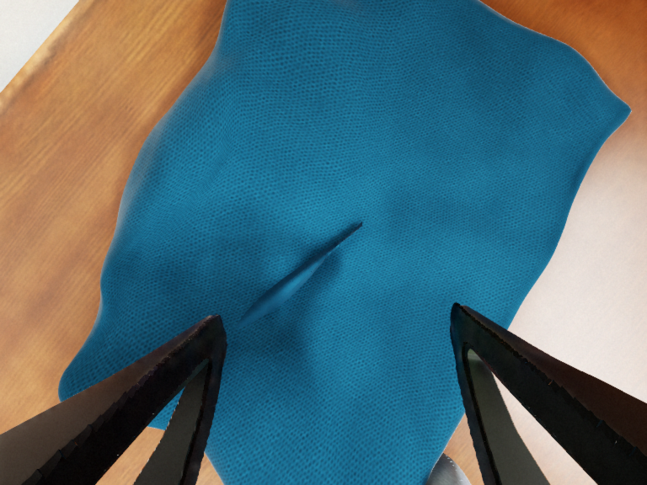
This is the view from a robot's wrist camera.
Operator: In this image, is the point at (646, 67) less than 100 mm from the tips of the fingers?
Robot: no
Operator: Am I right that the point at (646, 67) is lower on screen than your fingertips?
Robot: No.
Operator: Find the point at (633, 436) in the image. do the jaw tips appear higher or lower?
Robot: In the image, the jaw tips appear higher than the point at (633, 436).
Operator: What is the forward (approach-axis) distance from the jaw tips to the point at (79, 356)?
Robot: 1.5 cm forward.
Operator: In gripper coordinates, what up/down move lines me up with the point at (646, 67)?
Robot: Go 8.9 cm up.
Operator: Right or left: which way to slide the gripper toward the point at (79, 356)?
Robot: I'd say left.
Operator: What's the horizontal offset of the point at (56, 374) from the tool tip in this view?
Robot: It comes to 15.8 cm to the left.
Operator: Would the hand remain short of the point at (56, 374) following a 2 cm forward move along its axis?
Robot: yes
